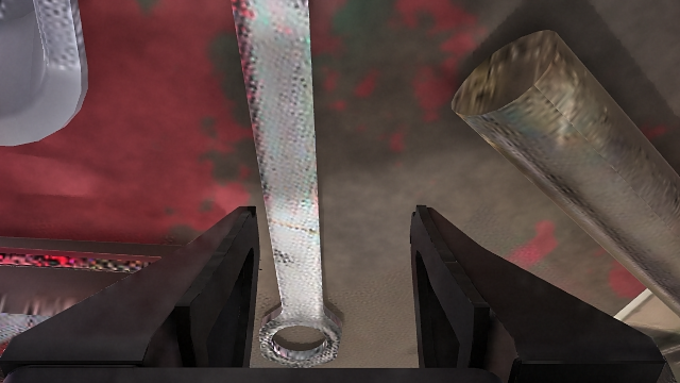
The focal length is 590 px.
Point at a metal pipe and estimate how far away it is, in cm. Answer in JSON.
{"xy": [579, 133], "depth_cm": 19.8}
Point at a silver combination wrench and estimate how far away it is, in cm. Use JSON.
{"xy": [294, 203], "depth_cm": 25.1}
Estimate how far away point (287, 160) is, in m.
0.23
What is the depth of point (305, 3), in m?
0.19
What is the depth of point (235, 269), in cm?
12.8
